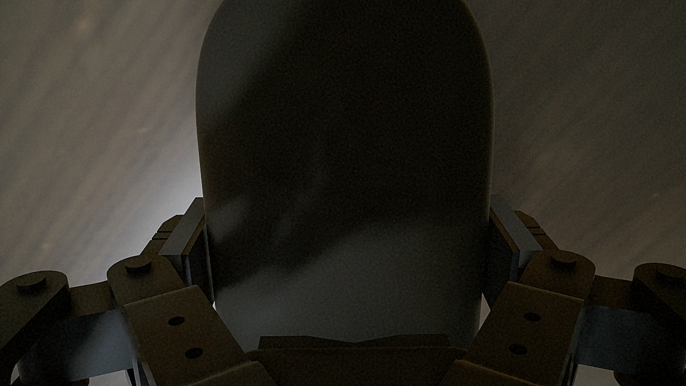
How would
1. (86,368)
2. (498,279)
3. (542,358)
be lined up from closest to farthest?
(542,358) → (86,368) → (498,279)

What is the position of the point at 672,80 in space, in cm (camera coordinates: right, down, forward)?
(11.5, -4.0, 19.0)

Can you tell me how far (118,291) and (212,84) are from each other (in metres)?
0.046

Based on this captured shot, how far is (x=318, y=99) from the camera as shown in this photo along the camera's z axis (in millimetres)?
114

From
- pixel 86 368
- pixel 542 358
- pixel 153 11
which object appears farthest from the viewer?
pixel 153 11

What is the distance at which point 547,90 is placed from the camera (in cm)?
19.2

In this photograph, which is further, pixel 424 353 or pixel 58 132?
pixel 58 132

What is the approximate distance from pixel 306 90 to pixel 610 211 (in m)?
0.148

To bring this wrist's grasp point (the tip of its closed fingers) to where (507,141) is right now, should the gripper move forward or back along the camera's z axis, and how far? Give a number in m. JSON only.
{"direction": "forward", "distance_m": 0.044}

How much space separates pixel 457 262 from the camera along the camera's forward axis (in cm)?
12.7

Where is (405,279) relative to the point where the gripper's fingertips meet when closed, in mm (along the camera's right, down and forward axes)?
(13, 11, -28)

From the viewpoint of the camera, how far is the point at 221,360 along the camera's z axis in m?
0.074

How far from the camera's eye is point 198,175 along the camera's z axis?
0.674ft

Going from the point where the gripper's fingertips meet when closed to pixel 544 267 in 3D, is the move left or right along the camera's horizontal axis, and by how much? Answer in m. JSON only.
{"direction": "right", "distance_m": 0.038}

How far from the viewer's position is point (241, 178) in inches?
4.68

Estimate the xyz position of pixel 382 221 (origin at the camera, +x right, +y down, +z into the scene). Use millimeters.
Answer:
(9, 6, 122)

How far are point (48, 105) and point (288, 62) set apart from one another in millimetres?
127

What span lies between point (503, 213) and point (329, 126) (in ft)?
0.166

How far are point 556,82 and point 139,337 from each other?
6.48 inches

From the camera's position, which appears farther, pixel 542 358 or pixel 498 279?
pixel 498 279

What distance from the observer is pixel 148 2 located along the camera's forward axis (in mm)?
184

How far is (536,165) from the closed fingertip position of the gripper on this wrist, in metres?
0.087

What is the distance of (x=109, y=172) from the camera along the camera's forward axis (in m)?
0.206

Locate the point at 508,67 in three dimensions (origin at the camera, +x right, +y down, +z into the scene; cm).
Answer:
(5.8, -4.4, 18.9)

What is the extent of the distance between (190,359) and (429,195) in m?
0.065

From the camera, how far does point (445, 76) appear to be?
11.4 cm

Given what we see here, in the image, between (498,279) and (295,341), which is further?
(498,279)
